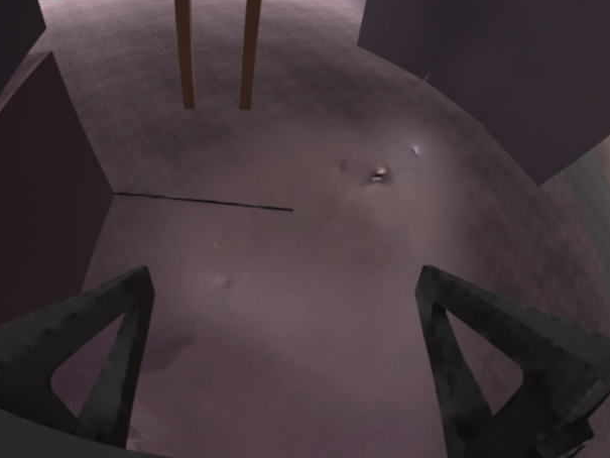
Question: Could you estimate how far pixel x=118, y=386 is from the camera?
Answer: 7.8 cm

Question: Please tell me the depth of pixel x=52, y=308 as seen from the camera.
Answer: 5.9 cm

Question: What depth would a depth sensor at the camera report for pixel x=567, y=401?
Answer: 4.2 cm

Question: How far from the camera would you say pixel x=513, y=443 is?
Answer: 5.3 cm

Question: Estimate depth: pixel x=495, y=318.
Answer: 6.9 cm

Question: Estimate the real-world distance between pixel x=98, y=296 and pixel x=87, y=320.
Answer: 0.8 cm

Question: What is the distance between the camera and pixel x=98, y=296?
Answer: 7.0 cm

